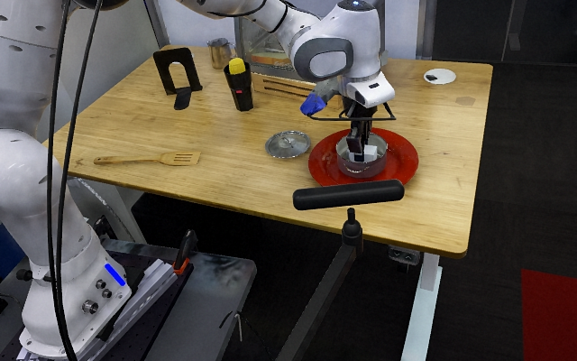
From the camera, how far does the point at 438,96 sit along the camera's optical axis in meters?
1.236

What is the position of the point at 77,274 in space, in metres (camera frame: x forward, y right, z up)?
(0.794, -0.383, -0.171)

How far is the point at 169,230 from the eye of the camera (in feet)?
4.928

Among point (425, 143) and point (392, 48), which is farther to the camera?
point (392, 48)

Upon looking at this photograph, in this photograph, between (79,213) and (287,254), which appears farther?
(287,254)

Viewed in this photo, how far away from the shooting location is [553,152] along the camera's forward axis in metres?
2.242

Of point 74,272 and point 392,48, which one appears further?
point 392,48

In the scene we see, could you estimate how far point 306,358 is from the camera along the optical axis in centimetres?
157.7

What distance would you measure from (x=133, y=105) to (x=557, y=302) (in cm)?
166.0

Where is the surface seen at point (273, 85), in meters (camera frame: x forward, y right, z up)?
(1.329, -0.045, 0.288)

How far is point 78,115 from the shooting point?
1420 millimetres

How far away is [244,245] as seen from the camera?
1.885m

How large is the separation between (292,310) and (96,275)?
104.1cm

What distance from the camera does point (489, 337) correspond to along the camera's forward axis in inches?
60.98

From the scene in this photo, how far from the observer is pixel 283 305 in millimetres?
1758

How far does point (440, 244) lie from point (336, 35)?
44.3cm

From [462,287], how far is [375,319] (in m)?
0.374

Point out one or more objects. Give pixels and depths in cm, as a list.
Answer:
- wooden slotted spatula [178, 157]: 117.1 cm
- pot lid [289, 139]: 116.2 cm
- black cup [241, 95]: 126.7 cm
- white grommet cover [444, 74]: 131.4 cm
- black bookend [185, 52]: 134.8 cm
- wooden slotted stand [295, 84]: 127.8 cm
